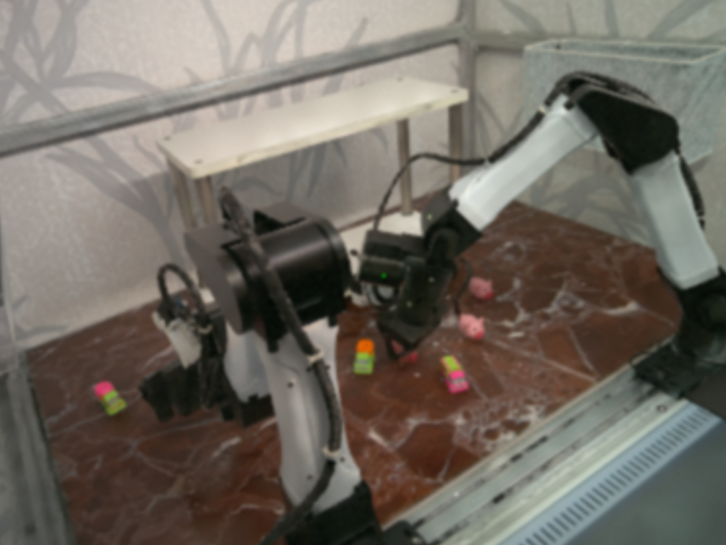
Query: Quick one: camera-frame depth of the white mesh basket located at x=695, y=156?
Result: 102.3 cm
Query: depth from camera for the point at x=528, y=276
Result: 112.1 cm
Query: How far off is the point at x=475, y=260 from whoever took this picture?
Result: 119.0 cm
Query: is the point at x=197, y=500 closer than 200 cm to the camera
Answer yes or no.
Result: yes
